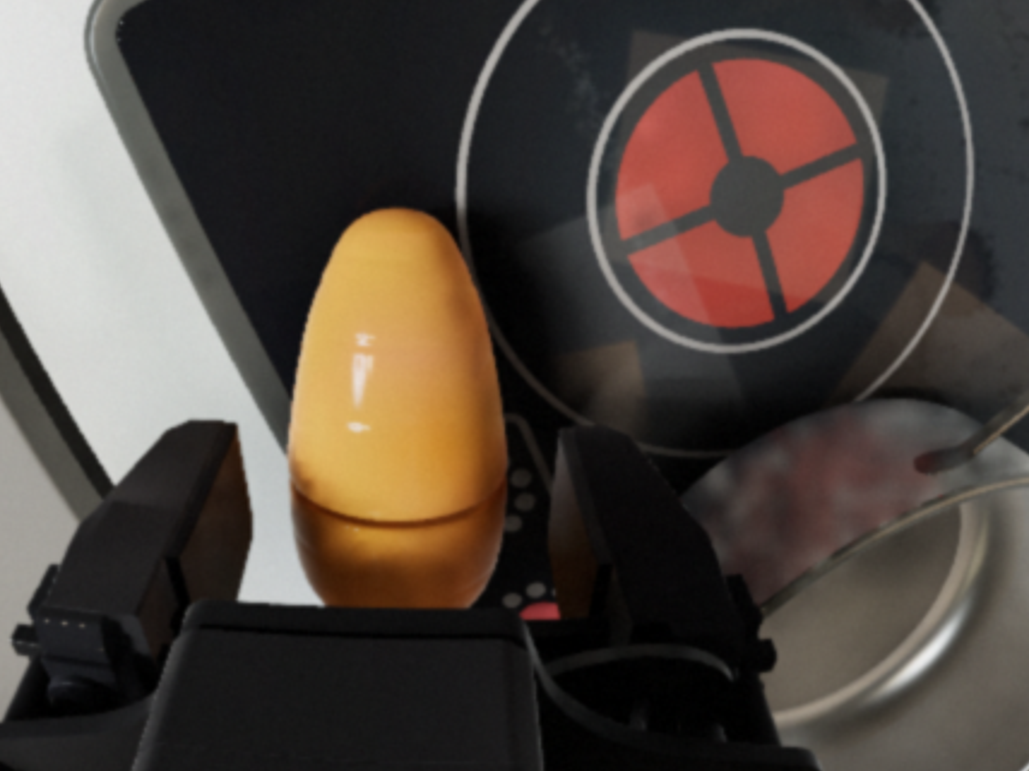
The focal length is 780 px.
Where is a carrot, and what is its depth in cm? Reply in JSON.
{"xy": [405, 375], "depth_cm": 10.8}
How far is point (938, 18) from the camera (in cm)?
12.5
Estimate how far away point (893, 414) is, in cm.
13.0
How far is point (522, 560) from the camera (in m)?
0.157
